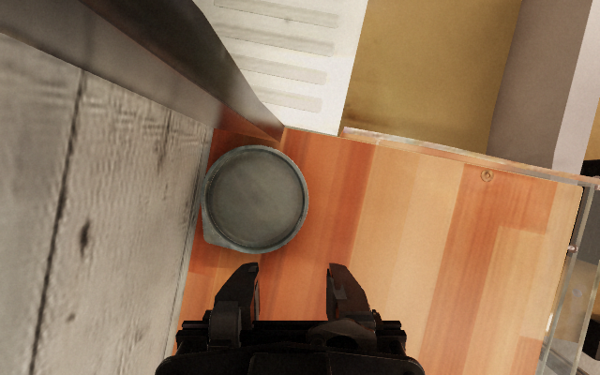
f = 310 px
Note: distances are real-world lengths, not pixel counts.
> How far is pixel (375, 231) away from pixel (443, 350)? Reply in plain English.
The direct distance between pixel (375, 231) and pixel (443, 350) works out to 0.092 m.
> What's the distance from my viewpoint to pixel (443, 350)? Reply in plain English.
Seen from the camera, pixel (443, 350) lies at a depth of 0.210 m.
> At what distance from the camera does pixel (43, 82) appear? Reply in plain English.
The z-distance from the camera to pixel (43, 82) is 0.083 m.
